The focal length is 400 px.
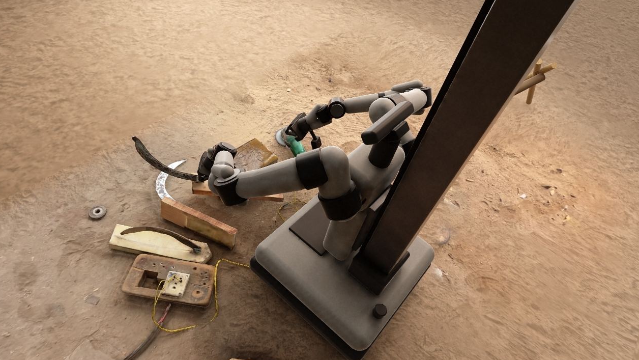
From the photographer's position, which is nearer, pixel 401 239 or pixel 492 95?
pixel 492 95

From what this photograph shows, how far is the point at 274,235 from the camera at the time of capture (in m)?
1.337

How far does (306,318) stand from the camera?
4.232ft

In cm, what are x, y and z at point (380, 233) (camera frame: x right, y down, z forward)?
(17.2, 15.0, 111.3)

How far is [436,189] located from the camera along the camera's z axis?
89.1cm

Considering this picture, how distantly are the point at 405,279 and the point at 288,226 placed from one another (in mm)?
427

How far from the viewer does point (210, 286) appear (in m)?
1.341

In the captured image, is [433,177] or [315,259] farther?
[315,259]

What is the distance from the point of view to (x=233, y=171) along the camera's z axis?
98.6 centimetres

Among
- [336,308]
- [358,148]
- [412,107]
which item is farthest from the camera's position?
[336,308]

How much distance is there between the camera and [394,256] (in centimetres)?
112.9

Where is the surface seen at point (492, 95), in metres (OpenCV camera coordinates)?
(0.302, -0.146, 0.691)

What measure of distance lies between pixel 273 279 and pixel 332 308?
233 mm

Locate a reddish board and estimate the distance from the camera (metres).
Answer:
(175,211), 1.466 metres

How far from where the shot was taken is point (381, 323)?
1217 millimetres

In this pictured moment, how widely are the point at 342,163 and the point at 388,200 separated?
0.208 metres

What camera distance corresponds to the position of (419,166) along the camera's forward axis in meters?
0.888

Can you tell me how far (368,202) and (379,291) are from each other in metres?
0.341
